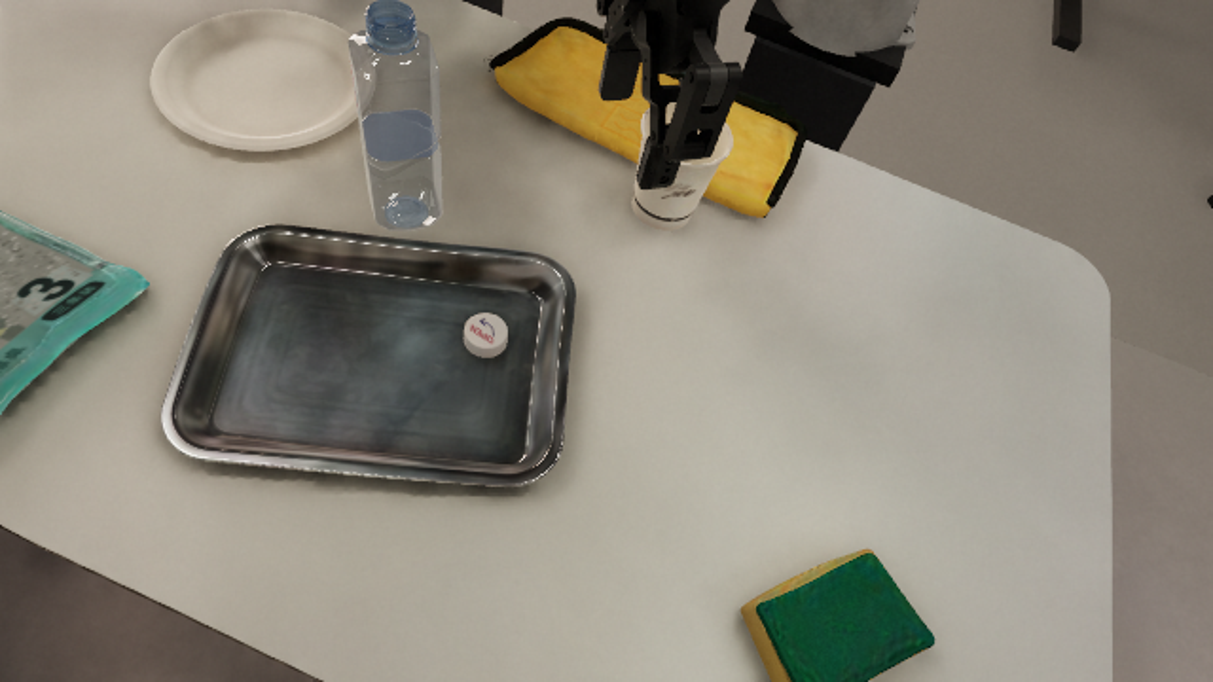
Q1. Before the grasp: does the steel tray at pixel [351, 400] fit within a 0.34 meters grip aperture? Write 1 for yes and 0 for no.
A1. 1

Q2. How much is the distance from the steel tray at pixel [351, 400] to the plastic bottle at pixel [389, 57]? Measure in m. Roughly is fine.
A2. about 0.23 meters

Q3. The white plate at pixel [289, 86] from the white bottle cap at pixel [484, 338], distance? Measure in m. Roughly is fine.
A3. about 0.32 meters

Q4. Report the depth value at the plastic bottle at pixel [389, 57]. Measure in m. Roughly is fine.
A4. about 0.47 meters

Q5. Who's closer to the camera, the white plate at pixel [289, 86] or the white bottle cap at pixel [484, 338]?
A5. the white bottle cap

